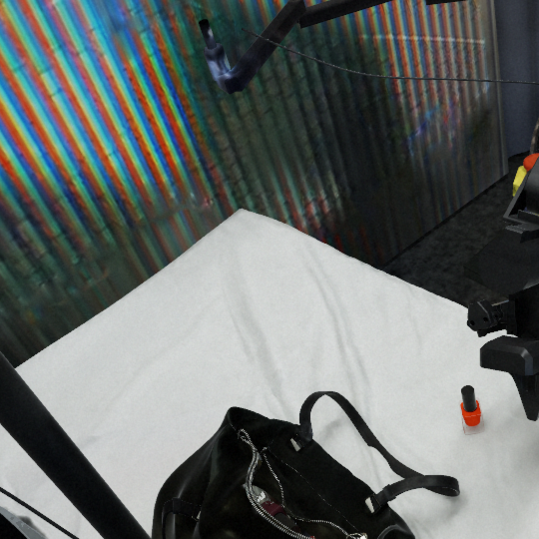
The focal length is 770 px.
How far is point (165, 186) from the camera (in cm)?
177.0
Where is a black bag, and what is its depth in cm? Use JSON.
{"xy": [213, 511], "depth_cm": 82.3}
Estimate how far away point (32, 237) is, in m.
1.624
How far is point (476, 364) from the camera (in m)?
1.089
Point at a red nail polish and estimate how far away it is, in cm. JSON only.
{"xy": [470, 420], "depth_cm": 98.9}
